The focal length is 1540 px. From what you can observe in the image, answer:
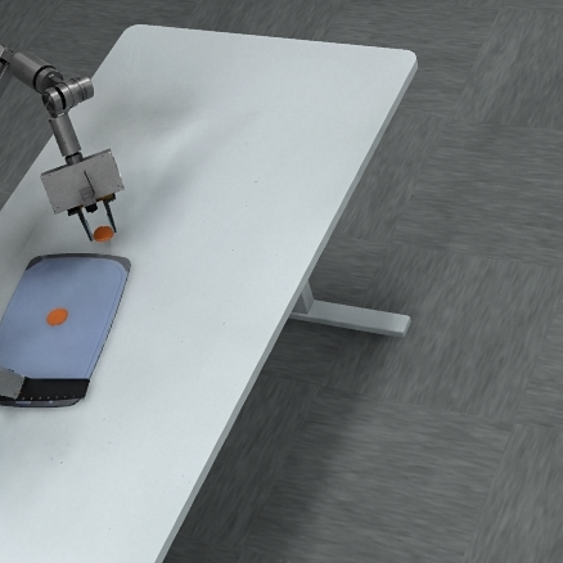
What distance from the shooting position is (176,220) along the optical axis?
324.0 centimetres

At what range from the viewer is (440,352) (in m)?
3.862

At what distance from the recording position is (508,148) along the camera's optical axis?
4308mm

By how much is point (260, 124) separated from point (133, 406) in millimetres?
790

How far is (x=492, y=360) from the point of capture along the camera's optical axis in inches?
149.99

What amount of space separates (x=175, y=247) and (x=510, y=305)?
3.581ft

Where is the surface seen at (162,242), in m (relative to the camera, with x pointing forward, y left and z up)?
(3.204, 0.247, 0.081)

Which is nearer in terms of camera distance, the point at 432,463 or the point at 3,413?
the point at 3,413

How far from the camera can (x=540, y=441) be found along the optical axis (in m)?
3.616

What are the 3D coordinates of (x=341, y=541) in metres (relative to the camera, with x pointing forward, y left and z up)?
(3.541, -0.138, -0.598)

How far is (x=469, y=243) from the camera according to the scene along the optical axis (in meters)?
4.094

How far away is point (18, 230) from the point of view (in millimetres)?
3325

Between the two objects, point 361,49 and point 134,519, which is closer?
point 134,519

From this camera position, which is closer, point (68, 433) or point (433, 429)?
point (68, 433)

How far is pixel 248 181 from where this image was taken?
3274 millimetres

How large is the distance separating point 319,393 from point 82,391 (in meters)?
1.017

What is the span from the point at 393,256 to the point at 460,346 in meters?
0.375
